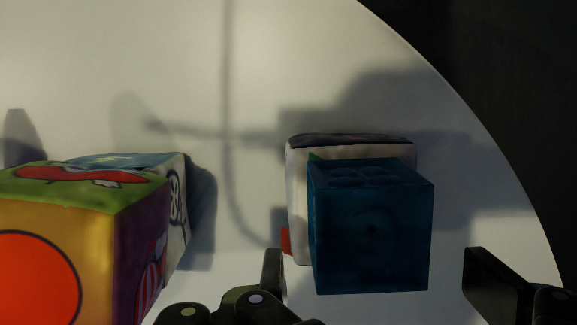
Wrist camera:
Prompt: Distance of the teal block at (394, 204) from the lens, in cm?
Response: ~17.5 cm

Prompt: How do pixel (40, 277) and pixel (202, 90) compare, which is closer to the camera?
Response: pixel (40, 277)

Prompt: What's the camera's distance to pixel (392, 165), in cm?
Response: ~21.4 cm

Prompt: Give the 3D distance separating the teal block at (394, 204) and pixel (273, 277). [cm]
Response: ~7.5 cm

